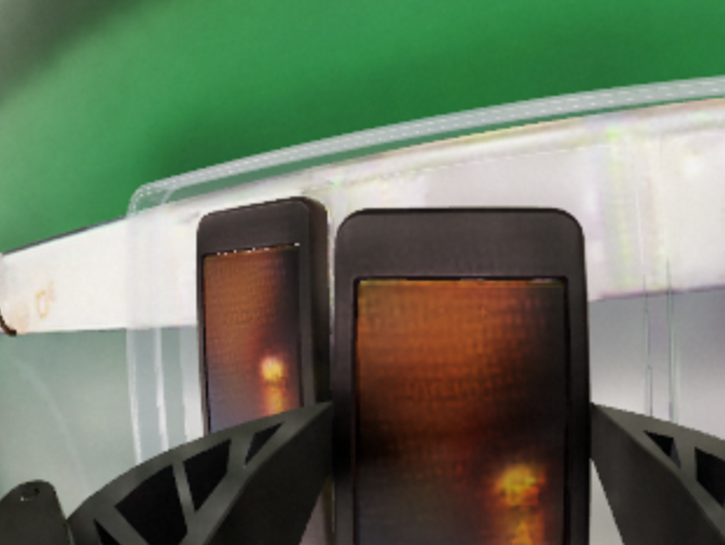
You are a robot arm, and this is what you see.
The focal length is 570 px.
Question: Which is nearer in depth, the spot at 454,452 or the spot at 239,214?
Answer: The spot at 454,452.

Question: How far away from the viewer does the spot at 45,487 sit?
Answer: Approx. 6.3 cm.

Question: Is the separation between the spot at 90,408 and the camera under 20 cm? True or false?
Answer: False.

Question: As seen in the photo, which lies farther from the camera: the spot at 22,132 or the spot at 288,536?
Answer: The spot at 22,132.

